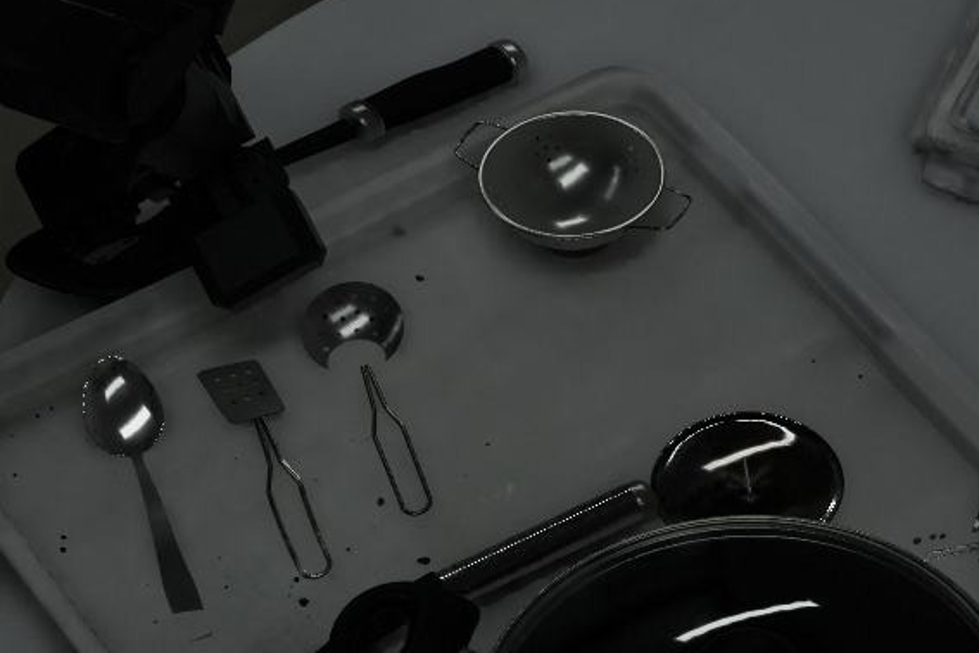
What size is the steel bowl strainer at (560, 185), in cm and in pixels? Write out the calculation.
Actual size ≈ 9.6 cm
Opposite edges: (482, 195), (666, 172)
Apparent size = √((666 - 482)² + (195 - 172)²) = 185 px
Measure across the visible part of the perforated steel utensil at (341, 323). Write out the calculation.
Actual size ≈ 5.3 cm
Opposite edges: (300, 330), (402, 315)
Apparent size = √((402 - 300)² + (330 - 315)²) = 103 px
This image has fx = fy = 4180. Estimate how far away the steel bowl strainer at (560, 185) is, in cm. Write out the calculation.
Distance from the camera = focal length · actual size / apparent size = 4180 · 9.6 / 185 = 216.9 cm
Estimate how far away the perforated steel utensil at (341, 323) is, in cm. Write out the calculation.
Distance from the camera = focal length · actual size / apparent size = 4180 · 5.3 / 103 = 215.1 cm
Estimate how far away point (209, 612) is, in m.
2.026
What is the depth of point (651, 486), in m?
2.065
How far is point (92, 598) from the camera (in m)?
2.035
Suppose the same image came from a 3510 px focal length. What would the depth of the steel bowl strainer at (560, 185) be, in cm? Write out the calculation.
Distance from the camera = focal length · actual size / apparent size = 3510 · 9.6 / 185 = 182.1 cm
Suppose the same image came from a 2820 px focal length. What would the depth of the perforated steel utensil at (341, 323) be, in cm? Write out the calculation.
Distance from the camera = focal length · actual size / apparent size = 2820 · 5.3 / 103 = 145.1 cm
